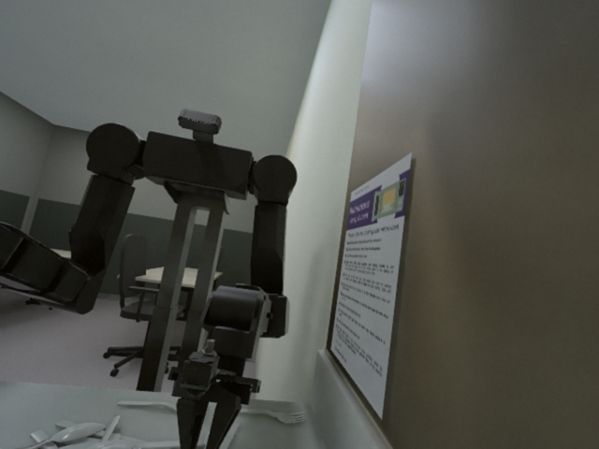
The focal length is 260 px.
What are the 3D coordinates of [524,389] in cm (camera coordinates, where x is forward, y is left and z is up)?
(14.6, -12.7, -9.3)

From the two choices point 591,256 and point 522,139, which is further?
point 522,139

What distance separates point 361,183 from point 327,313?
30.3cm

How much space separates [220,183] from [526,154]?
2.010 ft

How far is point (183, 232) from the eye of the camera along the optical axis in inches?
30.09

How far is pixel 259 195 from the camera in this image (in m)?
0.667

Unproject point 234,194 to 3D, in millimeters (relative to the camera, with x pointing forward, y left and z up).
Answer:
(713, 179, 84)

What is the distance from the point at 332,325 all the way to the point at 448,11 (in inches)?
18.80

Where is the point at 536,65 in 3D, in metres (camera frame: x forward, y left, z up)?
(0.172, -0.157, 0.106)

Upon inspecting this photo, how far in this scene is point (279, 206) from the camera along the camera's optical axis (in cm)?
68.3

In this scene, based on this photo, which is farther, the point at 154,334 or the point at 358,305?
the point at 154,334

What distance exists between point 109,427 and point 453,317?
0.437 m

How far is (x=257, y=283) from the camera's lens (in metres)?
0.686

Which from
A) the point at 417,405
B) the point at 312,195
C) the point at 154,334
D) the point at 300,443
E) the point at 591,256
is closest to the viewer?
the point at 591,256

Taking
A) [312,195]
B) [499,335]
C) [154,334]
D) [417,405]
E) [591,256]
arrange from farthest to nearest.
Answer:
1. [312,195]
2. [154,334]
3. [417,405]
4. [499,335]
5. [591,256]

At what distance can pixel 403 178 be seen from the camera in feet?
1.018

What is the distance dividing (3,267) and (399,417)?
2.029ft

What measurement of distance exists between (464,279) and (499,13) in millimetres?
218

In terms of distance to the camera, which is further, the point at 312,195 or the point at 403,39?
the point at 312,195

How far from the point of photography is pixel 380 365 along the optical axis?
0.950 feet

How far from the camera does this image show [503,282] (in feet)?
0.556

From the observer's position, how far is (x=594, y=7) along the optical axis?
0.144m

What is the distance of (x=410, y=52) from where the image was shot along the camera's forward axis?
0.358m
